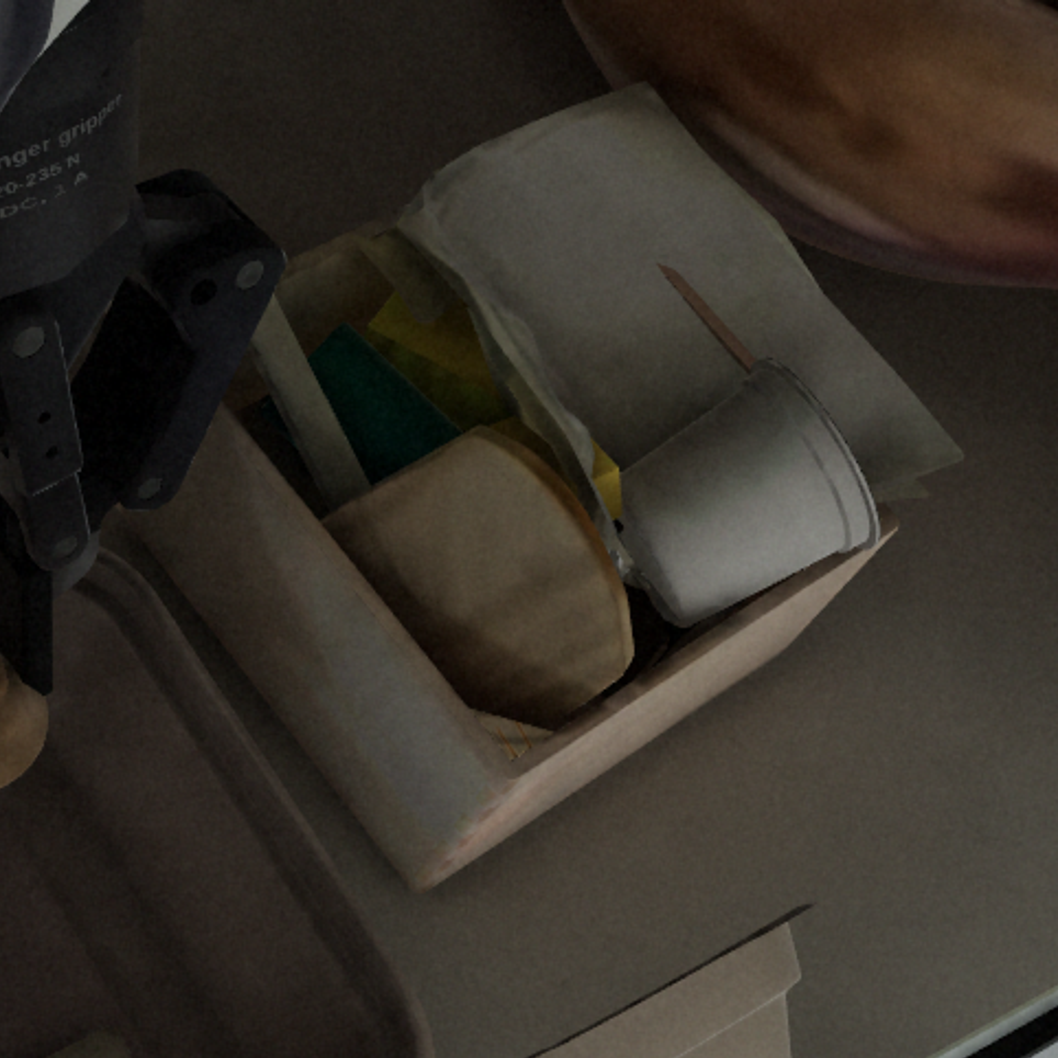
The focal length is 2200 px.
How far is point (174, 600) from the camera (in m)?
0.53
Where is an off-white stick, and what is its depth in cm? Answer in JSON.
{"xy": [282, 367], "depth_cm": 49.0}
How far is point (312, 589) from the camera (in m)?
0.48
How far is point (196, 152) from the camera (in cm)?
59.7
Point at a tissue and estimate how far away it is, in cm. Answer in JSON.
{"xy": [534, 242], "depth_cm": 52.2}
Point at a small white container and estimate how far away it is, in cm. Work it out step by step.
Location: (773, 437)
Edges: (692, 423), (785, 577)
Apparent size = √((785 − 692)² + (577 − 423)²) = 180 px
True size ≈ 4.0 cm
Distance = focal length × true size ÷ apparent size = 2200 × 4.0 ÷ 180 = 48.9 cm
